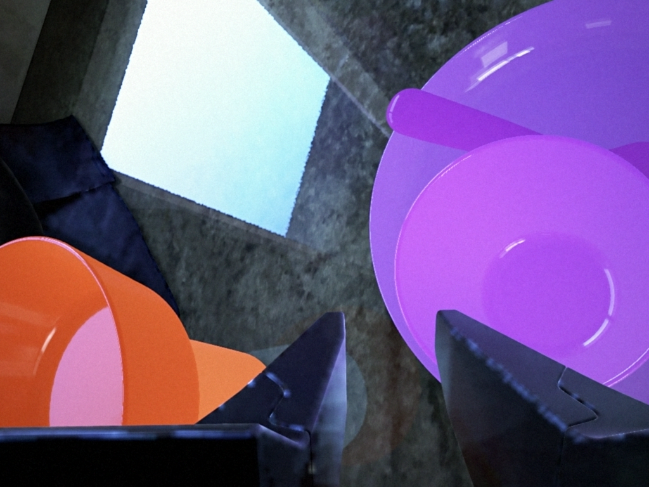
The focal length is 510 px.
The spot at pixel x=312, y=461 or the purple knife seen at x=423, y=123, which one's closer?
Answer: The spot at pixel x=312, y=461
camera to the spot at pixel x=59, y=224 distance pls
Report lengths in millimetres.
Answer: About 385 mm
How far into the scene is the spot at pixel x=319, y=475, counting from the camera in millimetres?
Answer: About 68 mm
